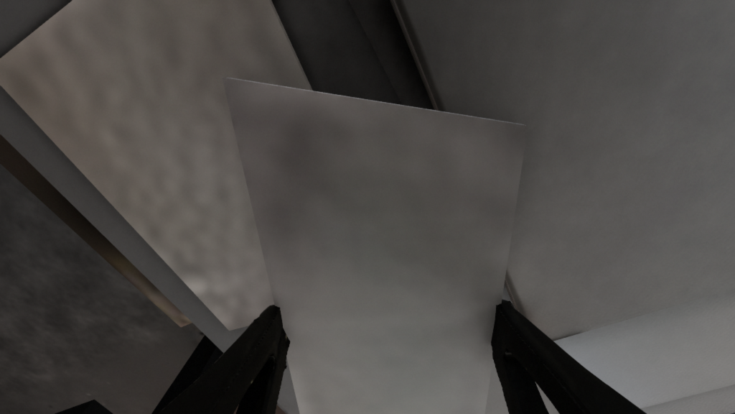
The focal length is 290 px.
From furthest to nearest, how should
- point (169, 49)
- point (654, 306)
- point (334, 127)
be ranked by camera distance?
point (654, 306) → point (169, 49) → point (334, 127)

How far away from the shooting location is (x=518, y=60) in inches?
4.02

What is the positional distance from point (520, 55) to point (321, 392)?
14.2cm

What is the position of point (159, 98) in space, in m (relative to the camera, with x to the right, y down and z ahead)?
(-0.090, -0.047, 0.126)

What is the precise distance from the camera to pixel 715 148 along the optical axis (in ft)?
0.367

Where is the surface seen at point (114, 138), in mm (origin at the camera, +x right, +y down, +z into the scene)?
(-116, -32, 134)

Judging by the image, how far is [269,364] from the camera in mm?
90

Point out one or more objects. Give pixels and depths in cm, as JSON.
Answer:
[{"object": "small offcut", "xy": [348, 213], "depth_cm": 8.2}]

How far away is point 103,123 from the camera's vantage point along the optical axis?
131mm

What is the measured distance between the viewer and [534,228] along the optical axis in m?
0.129

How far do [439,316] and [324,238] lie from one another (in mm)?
45

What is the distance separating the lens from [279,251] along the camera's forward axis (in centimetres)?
8.8

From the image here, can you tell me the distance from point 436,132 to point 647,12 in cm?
9.0

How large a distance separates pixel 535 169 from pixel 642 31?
2.12 inches

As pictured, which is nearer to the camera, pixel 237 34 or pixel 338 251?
pixel 338 251

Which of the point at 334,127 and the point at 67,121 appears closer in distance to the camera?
the point at 334,127

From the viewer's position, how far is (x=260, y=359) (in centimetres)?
8.0

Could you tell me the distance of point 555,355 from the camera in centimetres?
6.9
